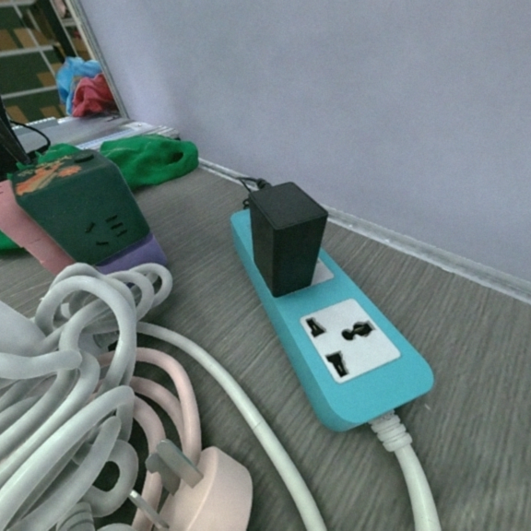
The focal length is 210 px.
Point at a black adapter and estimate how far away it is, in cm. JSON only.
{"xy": [299, 233], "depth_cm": 9.0}
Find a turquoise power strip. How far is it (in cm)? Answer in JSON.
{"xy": [387, 373], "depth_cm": 9.1}
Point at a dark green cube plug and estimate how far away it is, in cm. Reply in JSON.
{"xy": [73, 204], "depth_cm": 12.6}
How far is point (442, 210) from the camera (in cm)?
22.0
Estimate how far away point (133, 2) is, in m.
0.369
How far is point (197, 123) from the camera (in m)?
0.428
